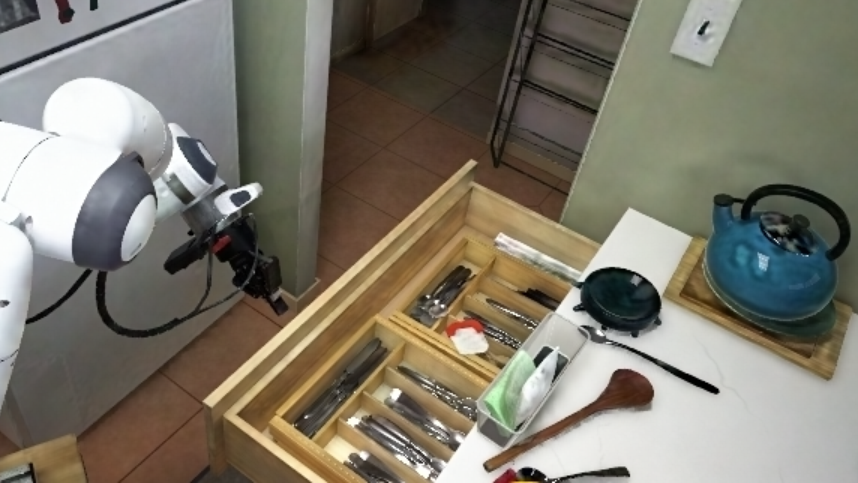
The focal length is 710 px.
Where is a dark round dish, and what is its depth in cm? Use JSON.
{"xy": [635, 305], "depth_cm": 117.5}
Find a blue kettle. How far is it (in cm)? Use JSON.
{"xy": [815, 276], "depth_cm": 110.3}
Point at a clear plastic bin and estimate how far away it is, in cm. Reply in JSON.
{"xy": [578, 338], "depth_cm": 107.6}
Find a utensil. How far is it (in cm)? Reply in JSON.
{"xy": [594, 332], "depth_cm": 114.6}
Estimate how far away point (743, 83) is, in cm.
117.5
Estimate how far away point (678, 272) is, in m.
1.268
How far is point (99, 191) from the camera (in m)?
0.627
